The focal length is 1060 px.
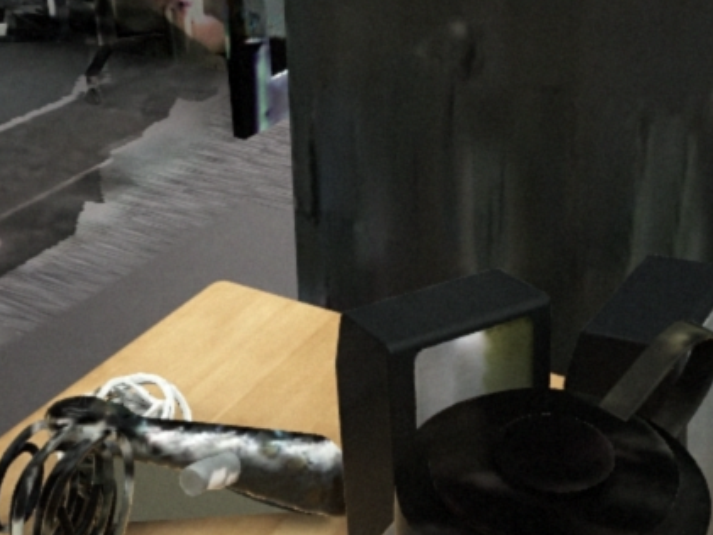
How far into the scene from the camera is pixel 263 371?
25.41 inches

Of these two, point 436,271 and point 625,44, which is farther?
point 436,271

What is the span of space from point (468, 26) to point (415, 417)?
513 mm

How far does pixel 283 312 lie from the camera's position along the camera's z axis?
705 millimetres

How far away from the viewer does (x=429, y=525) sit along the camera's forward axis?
0.23m

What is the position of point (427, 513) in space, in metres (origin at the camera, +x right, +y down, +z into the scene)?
(0.016, 0.054, 0.234)

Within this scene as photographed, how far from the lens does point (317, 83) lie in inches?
35.27

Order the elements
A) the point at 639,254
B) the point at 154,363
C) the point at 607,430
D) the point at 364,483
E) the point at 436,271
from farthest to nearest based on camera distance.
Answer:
the point at 436,271 → the point at 639,254 → the point at 154,363 → the point at 364,483 → the point at 607,430

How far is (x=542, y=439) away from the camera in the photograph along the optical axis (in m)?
0.24

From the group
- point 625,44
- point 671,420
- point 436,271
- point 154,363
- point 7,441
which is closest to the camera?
point 671,420

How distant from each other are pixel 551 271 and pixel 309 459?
1.421 feet

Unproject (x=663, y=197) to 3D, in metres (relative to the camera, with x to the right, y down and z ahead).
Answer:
(0.242, -0.055, 0.822)

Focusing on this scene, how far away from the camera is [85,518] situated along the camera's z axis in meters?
0.49

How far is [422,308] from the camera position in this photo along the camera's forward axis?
0.39 m

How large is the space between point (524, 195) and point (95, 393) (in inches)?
17.16

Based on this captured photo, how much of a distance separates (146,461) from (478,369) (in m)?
0.19

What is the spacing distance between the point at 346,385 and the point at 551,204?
19.69 inches

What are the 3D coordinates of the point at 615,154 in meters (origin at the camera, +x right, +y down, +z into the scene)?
(0.204, -0.089, 0.822)

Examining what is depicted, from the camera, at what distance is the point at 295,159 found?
36.93 inches

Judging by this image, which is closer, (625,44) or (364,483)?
(364,483)

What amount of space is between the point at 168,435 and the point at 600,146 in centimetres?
46.6

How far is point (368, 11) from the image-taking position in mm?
849
